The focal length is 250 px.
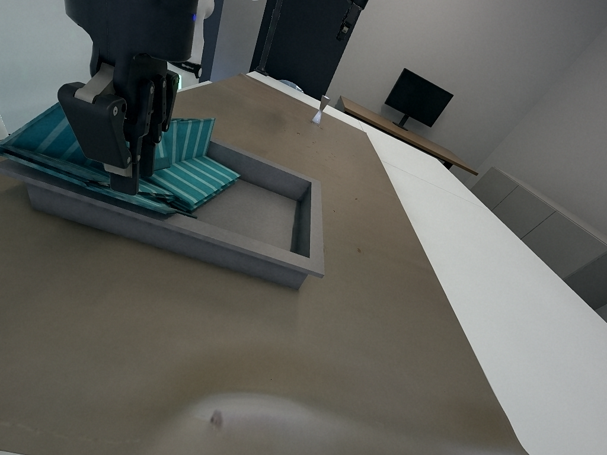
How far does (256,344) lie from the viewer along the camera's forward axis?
285 millimetres

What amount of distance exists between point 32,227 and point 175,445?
28.2 centimetres

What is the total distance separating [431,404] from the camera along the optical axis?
1.035 feet

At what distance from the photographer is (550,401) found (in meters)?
0.412

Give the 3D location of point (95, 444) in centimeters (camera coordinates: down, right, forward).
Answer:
(15.9, -15.3, 18.2)

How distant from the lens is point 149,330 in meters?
0.252

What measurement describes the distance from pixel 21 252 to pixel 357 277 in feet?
1.438

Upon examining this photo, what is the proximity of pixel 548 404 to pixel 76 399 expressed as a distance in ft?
2.077

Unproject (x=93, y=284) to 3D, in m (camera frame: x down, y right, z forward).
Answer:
(0.060, -0.222, 0.263)

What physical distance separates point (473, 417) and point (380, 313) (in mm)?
167

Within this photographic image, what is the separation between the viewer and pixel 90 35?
6.06 inches

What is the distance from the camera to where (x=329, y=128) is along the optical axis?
124.0 centimetres

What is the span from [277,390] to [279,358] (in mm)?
34

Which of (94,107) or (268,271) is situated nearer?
(94,107)

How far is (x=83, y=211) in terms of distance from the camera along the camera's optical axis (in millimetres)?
298

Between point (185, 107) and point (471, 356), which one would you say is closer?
point (471, 356)

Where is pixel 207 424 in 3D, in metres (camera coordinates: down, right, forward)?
(0.167, -0.081, 0.211)

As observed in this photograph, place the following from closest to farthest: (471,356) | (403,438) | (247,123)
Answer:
(403,438) → (471,356) → (247,123)

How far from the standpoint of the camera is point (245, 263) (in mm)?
340

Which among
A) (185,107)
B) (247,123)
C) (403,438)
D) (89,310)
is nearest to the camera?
(89,310)

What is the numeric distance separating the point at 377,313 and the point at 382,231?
0.272m

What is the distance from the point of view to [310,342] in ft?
1.031

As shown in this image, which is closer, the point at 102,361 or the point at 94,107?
the point at 94,107
